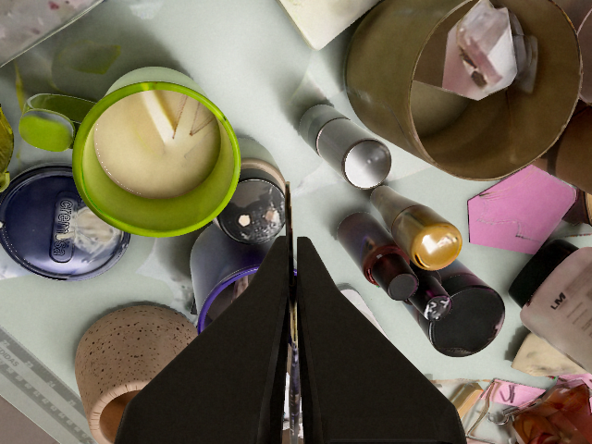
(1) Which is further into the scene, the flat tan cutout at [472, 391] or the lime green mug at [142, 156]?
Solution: the flat tan cutout
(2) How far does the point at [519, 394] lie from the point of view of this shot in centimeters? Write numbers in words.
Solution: fifty-seven centimetres
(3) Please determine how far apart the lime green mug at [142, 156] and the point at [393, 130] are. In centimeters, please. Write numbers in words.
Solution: sixteen centimetres
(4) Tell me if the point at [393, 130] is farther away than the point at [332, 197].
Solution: no
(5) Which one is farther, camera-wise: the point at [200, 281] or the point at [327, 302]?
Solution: the point at [200, 281]
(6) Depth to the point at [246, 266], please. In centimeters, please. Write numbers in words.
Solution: thirty-four centimetres
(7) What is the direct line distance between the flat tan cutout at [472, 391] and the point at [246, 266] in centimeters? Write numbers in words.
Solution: thirty-two centimetres
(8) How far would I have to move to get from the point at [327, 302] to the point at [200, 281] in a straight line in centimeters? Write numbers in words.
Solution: twenty-seven centimetres
